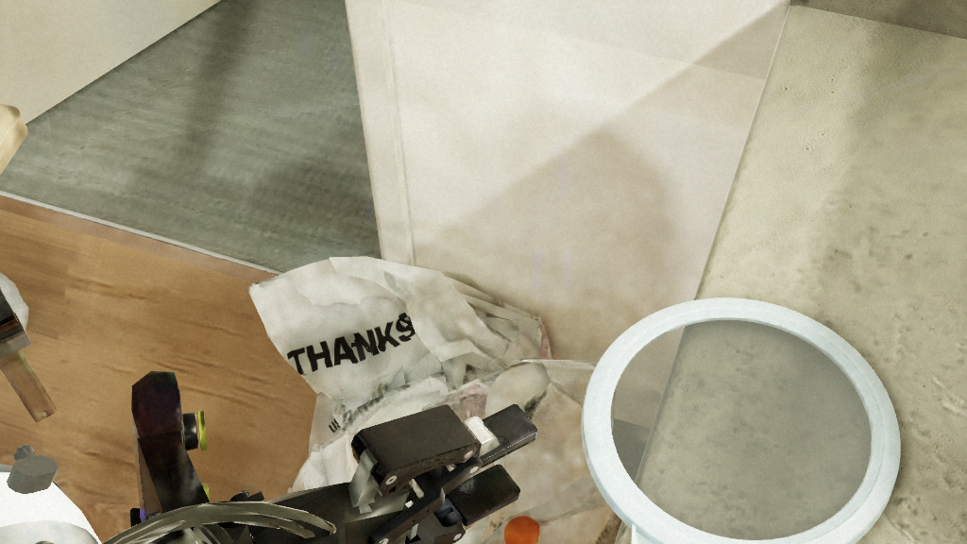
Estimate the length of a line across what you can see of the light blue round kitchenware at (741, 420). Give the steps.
Actual size ≈ 18.5 cm
Edge pixels: (581, 420), (897, 420)
Size in pixels = 897 - 581 = 316 px
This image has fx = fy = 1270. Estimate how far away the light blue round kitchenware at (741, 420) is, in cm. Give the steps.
Distance from the camera = focal length × actual size / size in pixels = 1270 × 18.5 / 316 = 74.4 cm
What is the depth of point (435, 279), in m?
1.390
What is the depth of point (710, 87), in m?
1.118
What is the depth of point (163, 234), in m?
2.007
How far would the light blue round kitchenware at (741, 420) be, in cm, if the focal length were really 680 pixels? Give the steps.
Distance from the camera = focal length × actual size / size in pixels = 680 × 18.5 / 316 = 39.8 cm
